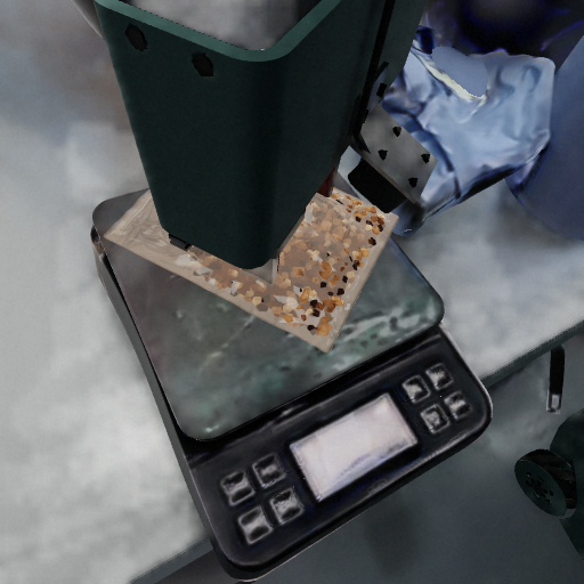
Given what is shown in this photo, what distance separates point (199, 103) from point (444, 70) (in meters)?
0.401

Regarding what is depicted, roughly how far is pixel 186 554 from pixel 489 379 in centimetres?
23.3

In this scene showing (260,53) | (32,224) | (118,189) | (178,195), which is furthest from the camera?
(118,189)

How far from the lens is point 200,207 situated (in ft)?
0.418

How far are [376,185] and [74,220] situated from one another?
0.876 feet

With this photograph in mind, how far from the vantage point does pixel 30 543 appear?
0.767 feet

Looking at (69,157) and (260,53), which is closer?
(260,53)

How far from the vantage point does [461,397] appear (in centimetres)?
27.4

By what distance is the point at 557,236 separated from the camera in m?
0.382

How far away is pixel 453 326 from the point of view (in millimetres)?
326

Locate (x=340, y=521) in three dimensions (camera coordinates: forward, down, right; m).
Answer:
(0.237, 0.124, 0.026)

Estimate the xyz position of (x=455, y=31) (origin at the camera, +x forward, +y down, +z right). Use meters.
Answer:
(0.429, -0.254, 0.160)

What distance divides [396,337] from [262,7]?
203mm

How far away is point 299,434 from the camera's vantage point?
248 millimetres

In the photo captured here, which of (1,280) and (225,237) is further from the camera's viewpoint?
(1,280)

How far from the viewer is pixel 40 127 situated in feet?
1.306

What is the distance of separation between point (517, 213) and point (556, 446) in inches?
36.65

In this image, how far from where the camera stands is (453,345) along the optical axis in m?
0.288

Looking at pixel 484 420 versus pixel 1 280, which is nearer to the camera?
pixel 484 420

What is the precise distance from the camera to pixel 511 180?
39.9 cm

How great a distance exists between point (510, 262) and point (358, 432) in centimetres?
20.7

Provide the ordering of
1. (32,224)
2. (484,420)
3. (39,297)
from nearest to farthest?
(484,420) → (39,297) → (32,224)

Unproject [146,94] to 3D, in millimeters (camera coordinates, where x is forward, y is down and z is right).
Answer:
(101, -46, -34)
